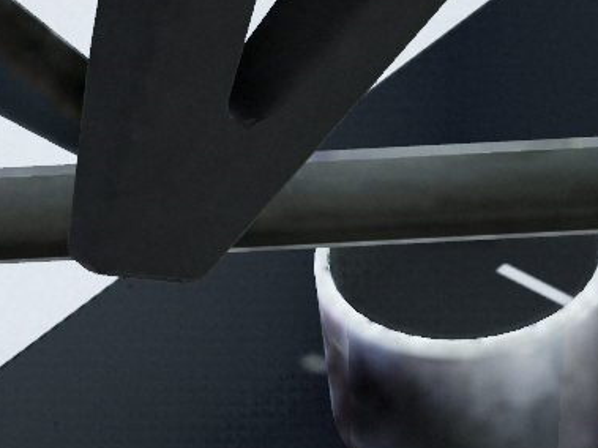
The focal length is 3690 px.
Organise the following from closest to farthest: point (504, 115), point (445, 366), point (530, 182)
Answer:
point (530, 182), point (445, 366), point (504, 115)

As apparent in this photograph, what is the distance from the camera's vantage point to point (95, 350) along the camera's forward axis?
49.4 centimetres

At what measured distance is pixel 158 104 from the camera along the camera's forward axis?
27.5 cm

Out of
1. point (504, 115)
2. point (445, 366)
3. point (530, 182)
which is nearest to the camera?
point (530, 182)

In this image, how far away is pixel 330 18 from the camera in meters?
0.287

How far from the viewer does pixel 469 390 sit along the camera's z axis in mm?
439

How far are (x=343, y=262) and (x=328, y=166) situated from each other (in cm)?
8.7

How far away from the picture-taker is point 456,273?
17.53 inches

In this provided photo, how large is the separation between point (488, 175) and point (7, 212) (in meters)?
0.047

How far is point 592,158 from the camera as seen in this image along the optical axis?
36.1cm

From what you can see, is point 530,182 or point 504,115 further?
point 504,115

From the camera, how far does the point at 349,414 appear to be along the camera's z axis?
453 millimetres

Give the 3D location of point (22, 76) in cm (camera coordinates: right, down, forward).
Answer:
(-2.2, -1.2, 29.1)

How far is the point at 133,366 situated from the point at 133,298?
0.045ft

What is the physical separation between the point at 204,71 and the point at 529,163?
90 mm

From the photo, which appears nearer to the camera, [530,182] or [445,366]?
[530,182]

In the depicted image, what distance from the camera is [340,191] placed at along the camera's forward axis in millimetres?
359

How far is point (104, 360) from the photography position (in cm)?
49.2

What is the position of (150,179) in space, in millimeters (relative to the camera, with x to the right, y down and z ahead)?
(-11, -3, 279)

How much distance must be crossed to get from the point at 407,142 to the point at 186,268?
0.233 m

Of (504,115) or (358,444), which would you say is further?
(504,115)

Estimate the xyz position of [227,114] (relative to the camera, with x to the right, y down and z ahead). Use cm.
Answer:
(-0.5, -0.8, 28.2)
